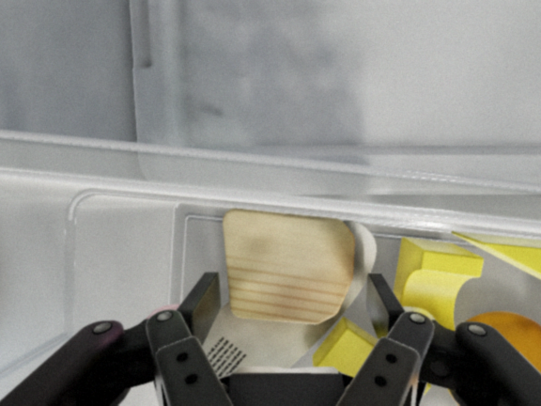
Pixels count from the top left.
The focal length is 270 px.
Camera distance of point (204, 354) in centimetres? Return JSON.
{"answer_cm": 8.1}

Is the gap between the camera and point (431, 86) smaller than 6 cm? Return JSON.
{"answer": false}

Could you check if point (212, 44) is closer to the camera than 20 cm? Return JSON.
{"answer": true}

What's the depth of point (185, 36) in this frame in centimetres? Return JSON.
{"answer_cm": 14.2}

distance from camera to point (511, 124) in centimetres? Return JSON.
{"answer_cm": 12.8}

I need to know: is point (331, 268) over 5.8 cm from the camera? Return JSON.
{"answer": true}

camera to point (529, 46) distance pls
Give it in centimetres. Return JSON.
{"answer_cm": 12.4}

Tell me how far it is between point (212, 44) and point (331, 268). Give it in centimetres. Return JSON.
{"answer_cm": 13.0}

